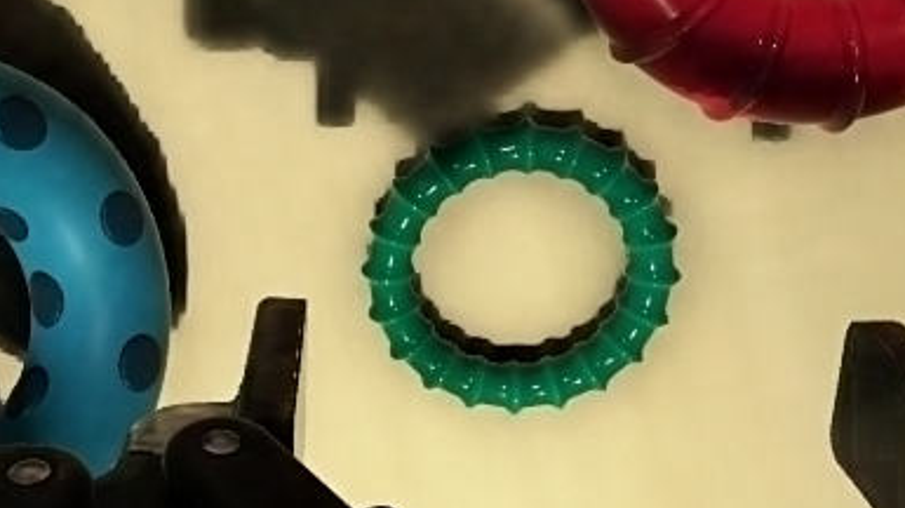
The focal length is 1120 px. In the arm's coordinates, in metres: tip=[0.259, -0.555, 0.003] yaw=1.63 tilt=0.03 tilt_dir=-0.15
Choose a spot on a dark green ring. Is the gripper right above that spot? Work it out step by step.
Dark green ring: at (428, 186)
Where the gripper would land: (509, 192)
Gap right in the image ≈ -0.018 m
Gap up in the image ≈ 0.005 m
Image right, in the arm's axes = (cos(yaw), sin(yaw)) = (cos(1.63), sin(1.63)) = (-0.059, 0.998)
Image up, in the arm's axes = (-sin(yaw), cos(yaw)) = (-0.998, -0.059)
Move = gap right × image right + gap up × image up = -0.018 × (-0.059, 0.998) + 0.005 × (-0.998, -0.059) = (-0.004, -0.018) m
Goal = tip + move = (0.259, -0.555) + (-0.004, -0.018) = (0.255, -0.573) m
Length of the move = √((-0.004)² + (-0.018)²) = 0.018 m
Lined up (within 0.02 m)? 0.018 < 0.02, so yes
